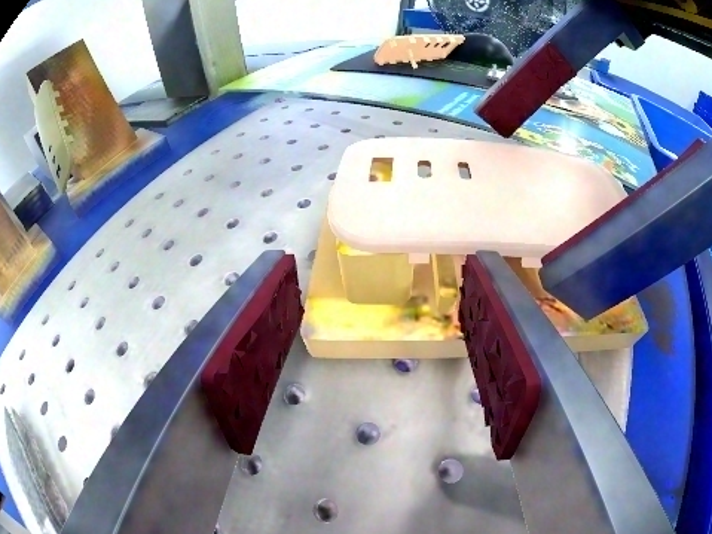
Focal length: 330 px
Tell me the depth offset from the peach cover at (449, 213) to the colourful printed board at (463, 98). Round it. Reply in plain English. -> The depth of the colourful printed board at (463, 98) exceeds that of the peach cover at (449, 213) by 15cm.
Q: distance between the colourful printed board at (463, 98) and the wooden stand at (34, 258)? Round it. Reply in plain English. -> Taking depth into account, the colourful printed board at (463, 98) and the wooden stand at (34, 258) are 33cm apart.
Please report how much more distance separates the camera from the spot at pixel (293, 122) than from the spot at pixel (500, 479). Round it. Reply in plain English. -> Taking the spot at pixel (500, 479) as the reference, the spot at pixel (293, 122) is farther away by 15cm.
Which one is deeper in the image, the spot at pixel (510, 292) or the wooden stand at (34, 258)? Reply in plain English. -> Between the wooden stand at (34, 258) and the spot at pixel (510, 292), the greater distance from the camera belongs to the wooden stand at (34, 258).
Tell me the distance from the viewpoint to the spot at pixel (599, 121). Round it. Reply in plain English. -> The distance between the lens and the spot at pixel (599, 121) is 21cm.
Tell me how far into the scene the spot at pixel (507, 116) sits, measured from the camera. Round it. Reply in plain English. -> From the lens, the spot at pixel (507, 116) is about 11cm away.
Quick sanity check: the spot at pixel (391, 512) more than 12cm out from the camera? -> no
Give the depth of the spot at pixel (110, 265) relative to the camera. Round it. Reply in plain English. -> The range from the camera to the spot at pixel (110, 265) is 14cm.
